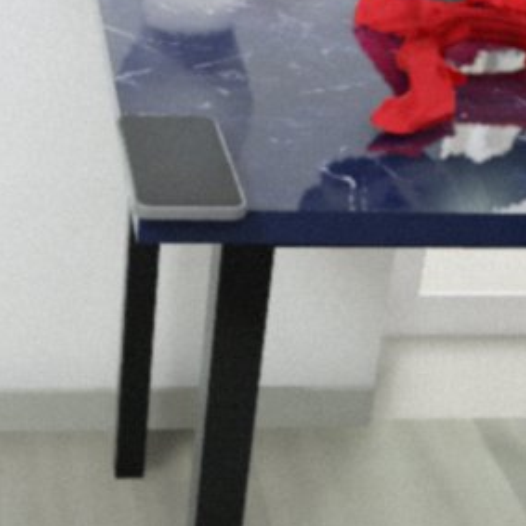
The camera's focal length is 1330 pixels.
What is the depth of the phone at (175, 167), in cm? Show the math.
Actual size ≈ 7.5 cm
Edge pixels: (124, 167), (231, 167)
Apparent size = 231 - 124 = 107 px
Distance from the camera = focal length * actual size / apparent size = 1330 * 7.5 / 107 = 93.2 cm
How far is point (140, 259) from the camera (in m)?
1.69
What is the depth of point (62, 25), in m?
1.67
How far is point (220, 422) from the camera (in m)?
1.05
